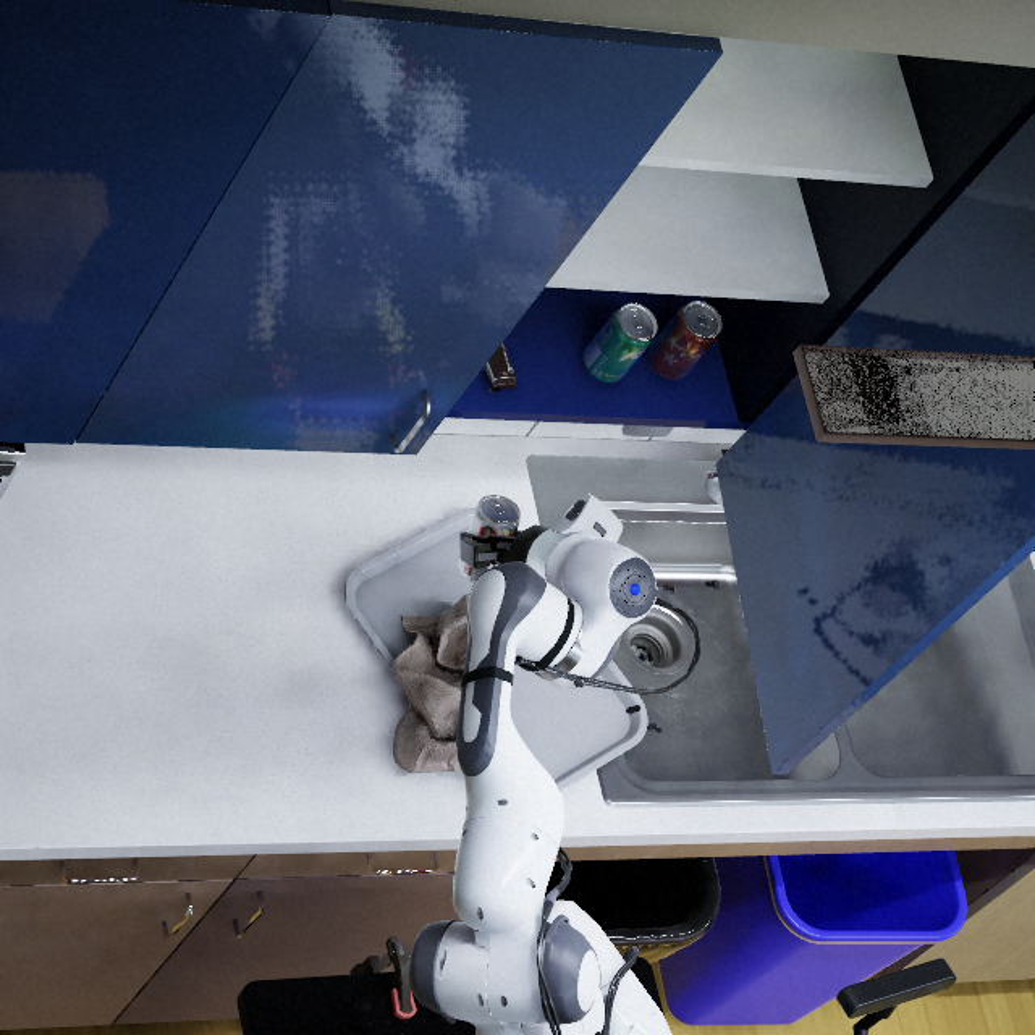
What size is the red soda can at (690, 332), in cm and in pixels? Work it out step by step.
Real span ≈ 11.0 cm
Edge pixels: (656, 373), (713, 307)
Span in the image = √((713 − 656)² + (373 − 307)²) = 87 px
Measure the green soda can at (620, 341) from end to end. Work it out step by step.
Real span ≈ 11.2 cm
Edge pixels: (592, 376), (648, 309)
Span in the image = √((648 − 592)² + (376 − 309)²) = 87 px
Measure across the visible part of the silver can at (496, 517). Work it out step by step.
Real span ≈ 5.7 cm
Edge pixels: (473, 510), (518, 524)
Span in the image = √((518 − 473)² + (524 − 510)²) = 47 px
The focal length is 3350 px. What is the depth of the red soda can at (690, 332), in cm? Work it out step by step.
Distance from the camera = focal length × real span ÷ span in the image = 3350 × 11.0 ÷ 87 = 423.6 cm
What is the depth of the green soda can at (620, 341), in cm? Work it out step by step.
Distance from the camera = focal length × real span ÷ span in the image = 3350 × 11.2 ÷ 87 = 431.3 cm
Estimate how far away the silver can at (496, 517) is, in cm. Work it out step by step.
Distance from the camera = focal length × real span ÷ span in the image = 3350 × 5.7 ÷ 47 = 406.3 cm
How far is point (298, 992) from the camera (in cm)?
434.4
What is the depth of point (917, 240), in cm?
386.8
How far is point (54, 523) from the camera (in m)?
4.477
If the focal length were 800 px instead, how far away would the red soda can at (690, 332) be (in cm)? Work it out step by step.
Distance from the camera = focal length × real span ÷ span in the image = 800 × 11.0 ÷ 87 = 101.1 cm
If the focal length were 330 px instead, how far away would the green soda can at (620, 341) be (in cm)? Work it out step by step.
Distance from the camera = focal length × real span ÷ span in the image = 330 × 11.2 ÷ 87 = 42.5 cm
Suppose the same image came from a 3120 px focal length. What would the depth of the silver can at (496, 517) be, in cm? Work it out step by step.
Distance from the camera = focal length × real span ÷ span in the image = 3120 × 5.7 ÷ 47 = 378.4 cm
